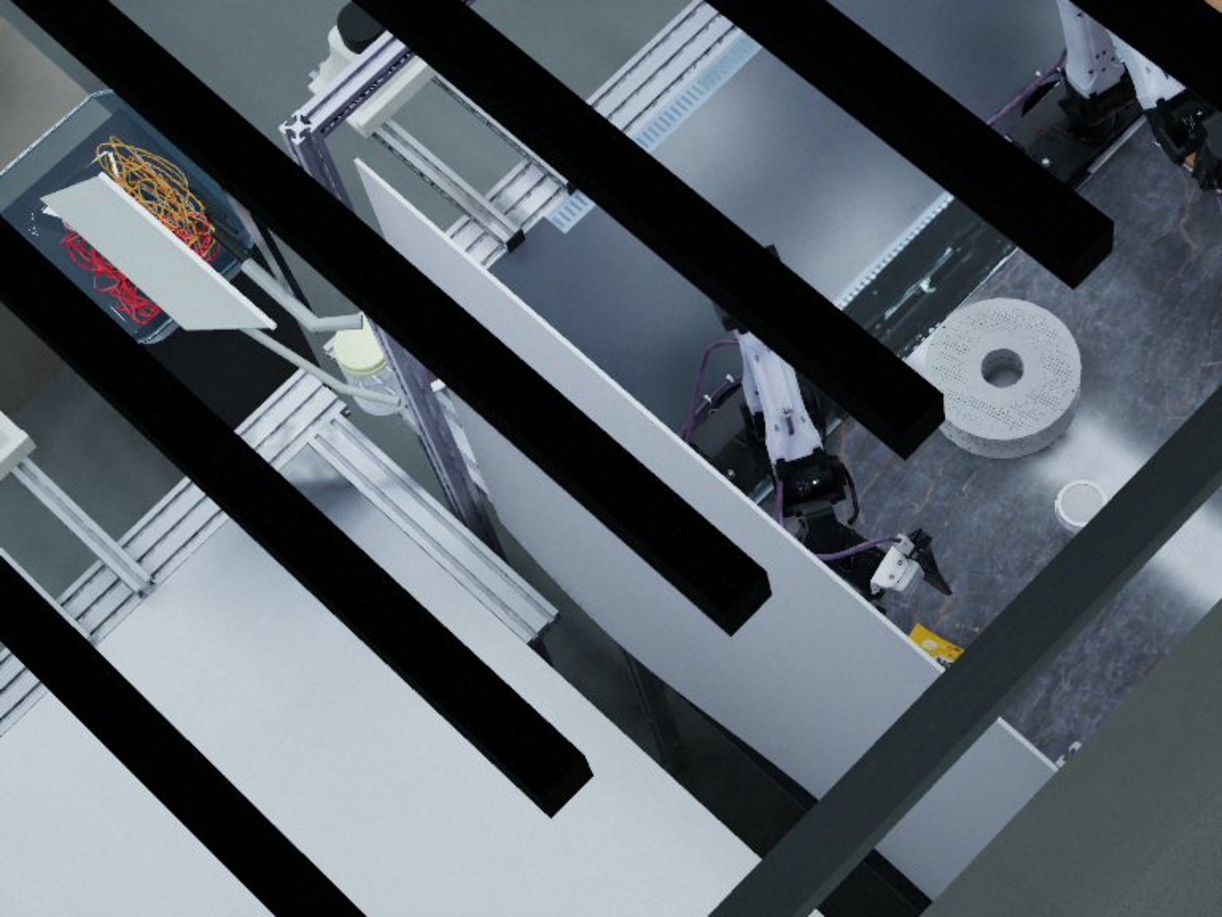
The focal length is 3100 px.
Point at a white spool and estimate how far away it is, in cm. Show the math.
Pixel: (1020, 355)
Edges: (984, 301), (1027, 455)
Apparent size = √((1027 − 984)² + (455 − 301)²) = 160 px
Actual size ≈ 20.9 cm
Distance = focal length × actual size / apparent size = 3100 × 20.9 / 160 = 404.9 cm
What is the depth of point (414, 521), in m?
4.104
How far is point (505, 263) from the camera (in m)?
4.233
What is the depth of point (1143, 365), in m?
4.055
